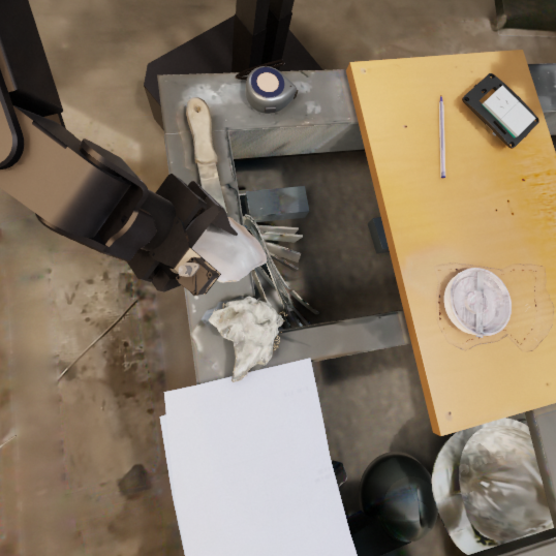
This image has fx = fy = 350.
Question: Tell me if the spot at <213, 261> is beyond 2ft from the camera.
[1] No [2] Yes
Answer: 1

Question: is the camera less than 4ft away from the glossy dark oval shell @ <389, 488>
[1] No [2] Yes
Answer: 2

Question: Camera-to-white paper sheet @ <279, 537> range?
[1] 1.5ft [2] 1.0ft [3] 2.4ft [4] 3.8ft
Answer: 1

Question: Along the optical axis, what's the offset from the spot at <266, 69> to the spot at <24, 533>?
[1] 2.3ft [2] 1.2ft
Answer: 1

